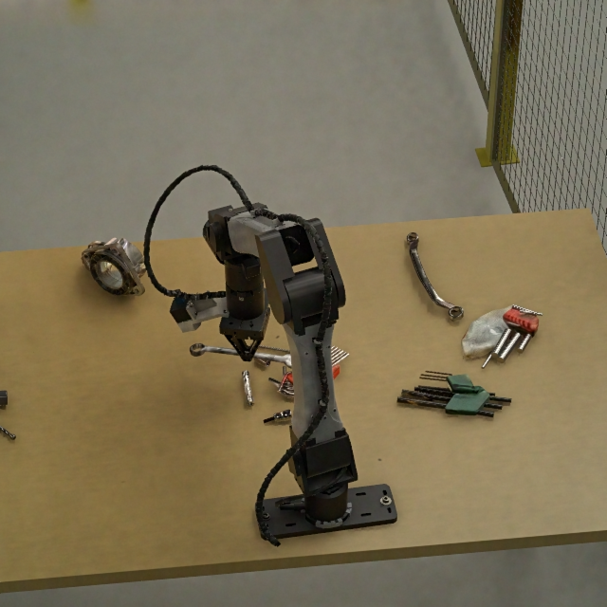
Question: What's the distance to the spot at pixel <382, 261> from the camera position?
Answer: 3.52 m

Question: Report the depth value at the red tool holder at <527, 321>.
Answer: 3.37 m

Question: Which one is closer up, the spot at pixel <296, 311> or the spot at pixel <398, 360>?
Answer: the spot at pixel <296, 311>

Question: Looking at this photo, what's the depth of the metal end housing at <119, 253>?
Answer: 3.40 m

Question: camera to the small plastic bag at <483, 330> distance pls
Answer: 3.37 m

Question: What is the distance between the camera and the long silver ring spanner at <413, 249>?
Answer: 3.50 m

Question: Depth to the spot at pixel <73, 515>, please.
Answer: 3.12 m

